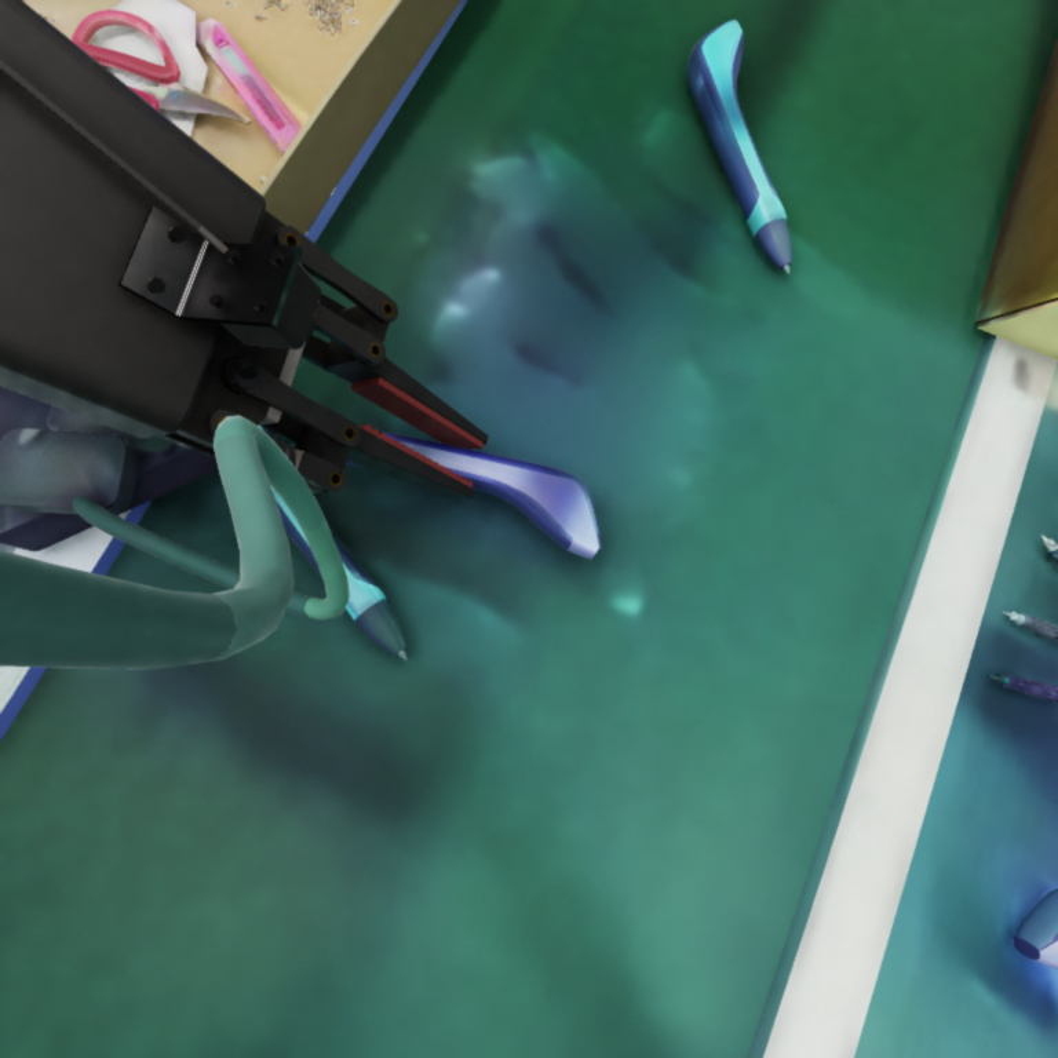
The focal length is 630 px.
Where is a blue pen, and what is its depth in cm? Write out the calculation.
Location: (769, 227)
Endpoints: (709, 32), (760, 247)
Size in the image = sqrt((760 - 709)^2 + (247 - 32)^2) = 221 px
Actual size: about 14.2 cm
Depth = focal length * actual size / size in the image = 630 * 14.2 / 221 = 40.5 cm
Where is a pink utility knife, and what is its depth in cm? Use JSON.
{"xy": [219, 39], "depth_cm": 37.1}
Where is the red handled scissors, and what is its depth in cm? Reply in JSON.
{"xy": [185, 95], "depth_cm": 35.8}
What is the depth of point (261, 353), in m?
0.23
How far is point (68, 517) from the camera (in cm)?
29.7
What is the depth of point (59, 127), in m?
0.17
